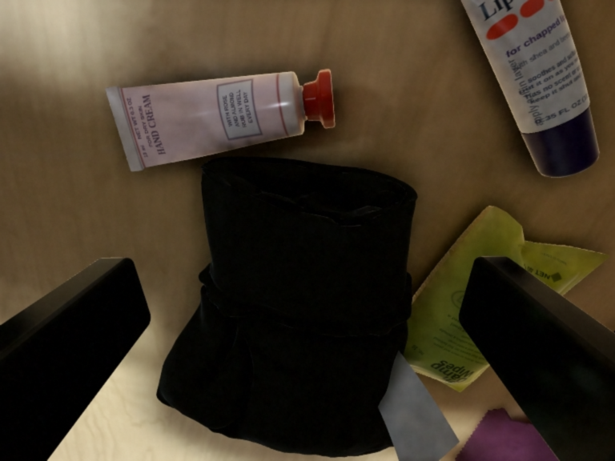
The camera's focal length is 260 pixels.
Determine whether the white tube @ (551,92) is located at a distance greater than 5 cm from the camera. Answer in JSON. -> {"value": true}
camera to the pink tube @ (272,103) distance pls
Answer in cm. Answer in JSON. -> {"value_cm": 8.0}
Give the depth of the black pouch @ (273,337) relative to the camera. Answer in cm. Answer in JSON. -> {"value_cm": 9.8}
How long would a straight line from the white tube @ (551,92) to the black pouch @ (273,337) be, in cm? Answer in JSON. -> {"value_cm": 12.3}
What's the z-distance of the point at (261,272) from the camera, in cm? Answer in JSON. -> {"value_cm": 8.7}
